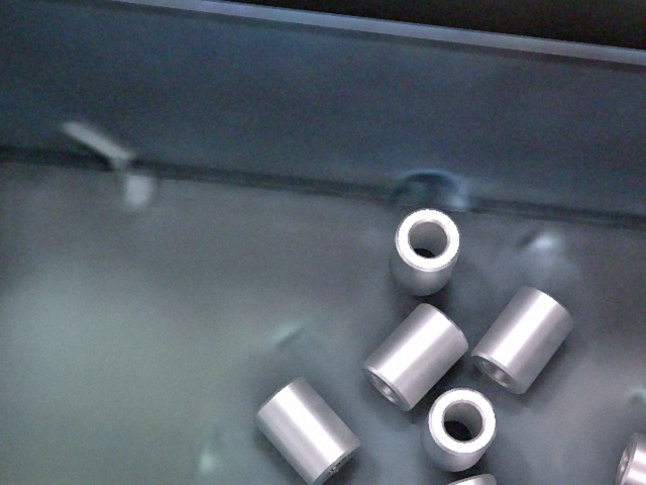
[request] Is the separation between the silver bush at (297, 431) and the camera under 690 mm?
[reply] Yep.
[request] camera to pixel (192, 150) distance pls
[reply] Approximately 368 mm.
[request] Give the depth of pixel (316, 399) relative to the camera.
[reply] Approximately 347 mm.
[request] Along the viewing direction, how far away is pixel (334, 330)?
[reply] Approximately 365 mm.
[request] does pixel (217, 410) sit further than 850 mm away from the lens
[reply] Nope.
